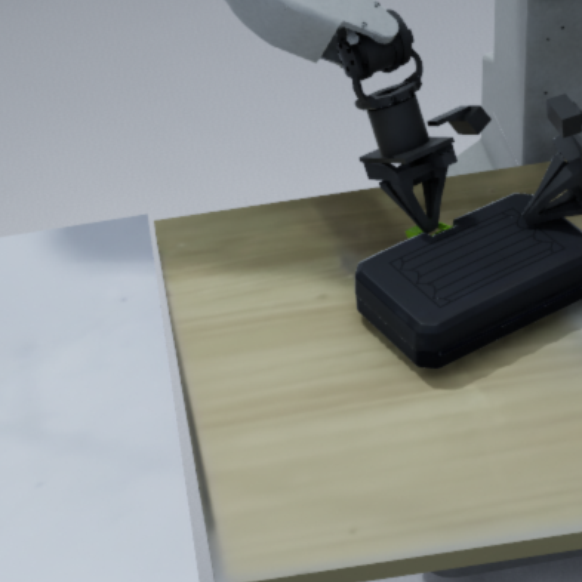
> Pick the nearer of the surface at column 252, row 311 and the surface at column 147, row 94.
The surface at column 252, row 311 is nearer.
> Find the depth of the black tool case at pixel column 421, row 305.
It's 1.92 metres away.
> Guess how far the surface at column 362, row 52 is from the lens.
Looks like 1.96 metres.
> Is the camera closer to the surface at column 230, row 104 than to the surface at column 394, row 239? Write 1 for yes and 0 for no.
0
> At what distance from the camera does the surface at column 536, row 450 appear?
Approximately 1.83 metres.
> is the camera less than 2.5 metres away from the surface at column 453, row 385
Write 1 for yes and 0 for no.
1
